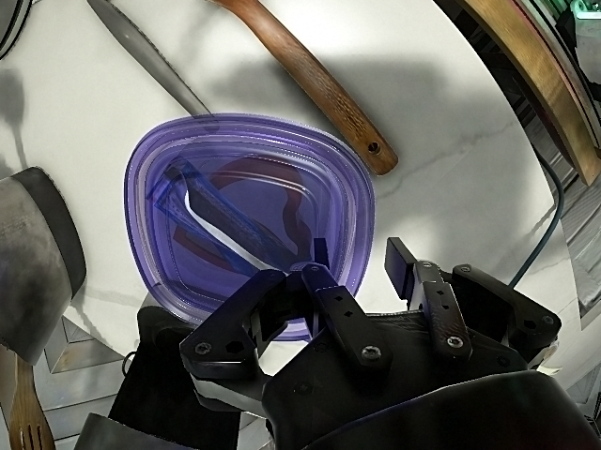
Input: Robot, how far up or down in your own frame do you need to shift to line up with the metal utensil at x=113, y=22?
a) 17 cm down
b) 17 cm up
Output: b
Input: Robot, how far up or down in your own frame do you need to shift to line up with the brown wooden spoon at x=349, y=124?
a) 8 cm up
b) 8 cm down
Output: a
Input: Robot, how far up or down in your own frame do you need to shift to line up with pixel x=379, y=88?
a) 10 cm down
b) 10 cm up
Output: b
